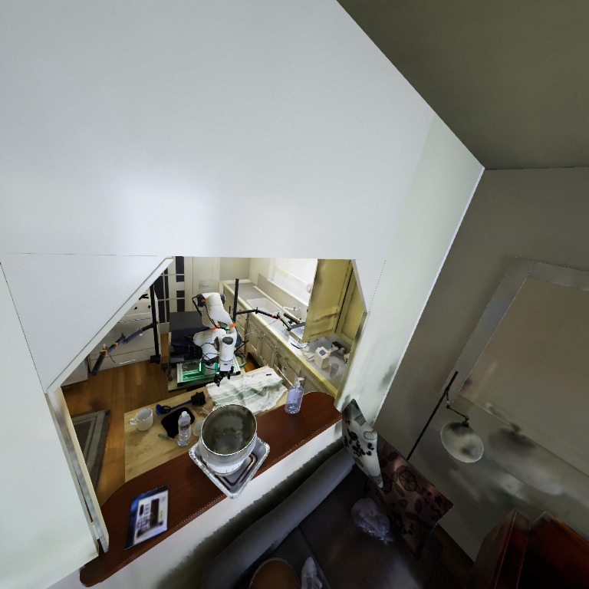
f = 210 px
Which one is deeper in the image, the foil tray at (260,449) or the cabinet door at (336,271)? Format: JSON
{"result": "cabinet door"}
Camera-to-booklet at (144,511) range? Measure in mm. Format: JSON
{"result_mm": 846}
Which is farther from the spot the photo was taken from, the surface at (587,84) or the surface at (129,468)? Format: JSON
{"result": "surface at (129,468)"}
How far from the camera would you say the steel bowl at (228,421) is? Measure in mm. Format: JSON
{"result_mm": 1119}
Tell me how far into the scene the surface at (455,161) sits, measured from the camera. Measure in mm. Format: JSON
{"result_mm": 1133}
Where along the depth axis is the surface at (248,373), counting from the camera? Measure in mm. Format: JSON
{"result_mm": 1858}
For the log: distance between the cabinet door at (336,271) and the steel bowl at (228,421)? Measure in mm. Format: JSON
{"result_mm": 1289}
Can you estimate how far the surface at (248,373) is from the foil tray at (260,449)? Measure in mm. Format: JSON
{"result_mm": 793}
